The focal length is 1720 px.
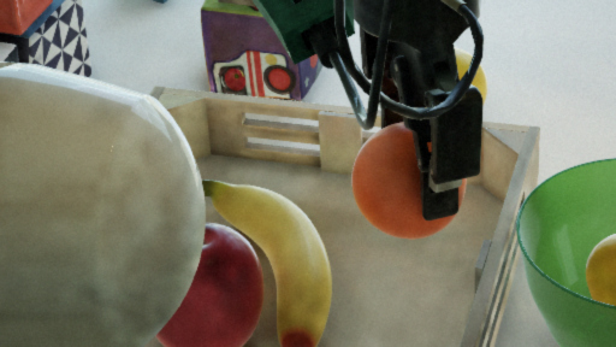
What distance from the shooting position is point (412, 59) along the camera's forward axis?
980 mm

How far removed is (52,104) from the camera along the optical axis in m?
0.586

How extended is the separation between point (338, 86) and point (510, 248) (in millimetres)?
286

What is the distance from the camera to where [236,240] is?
1.050m

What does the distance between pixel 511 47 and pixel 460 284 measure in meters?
0.313

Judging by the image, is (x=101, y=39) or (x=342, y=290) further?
(x=101, y=39)

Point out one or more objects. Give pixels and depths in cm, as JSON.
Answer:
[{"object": "yellow banana", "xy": [271, 215], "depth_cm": 113.1}]

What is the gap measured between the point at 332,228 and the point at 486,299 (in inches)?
7.00

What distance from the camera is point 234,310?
1.037 metres

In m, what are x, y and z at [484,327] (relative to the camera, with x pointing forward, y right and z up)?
(1.037, 0.106, -0.093)

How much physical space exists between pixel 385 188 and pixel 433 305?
0.114m

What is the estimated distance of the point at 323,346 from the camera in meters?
1.075

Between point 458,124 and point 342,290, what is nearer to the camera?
point 458,124

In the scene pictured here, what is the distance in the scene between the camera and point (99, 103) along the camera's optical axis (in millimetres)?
591

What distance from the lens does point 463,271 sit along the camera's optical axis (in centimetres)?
112.9

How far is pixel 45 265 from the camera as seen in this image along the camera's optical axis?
570mm

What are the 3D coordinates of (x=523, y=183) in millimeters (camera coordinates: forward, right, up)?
(1126, 141, -7)

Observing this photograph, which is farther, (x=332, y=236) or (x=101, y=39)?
(x=101, y=39)
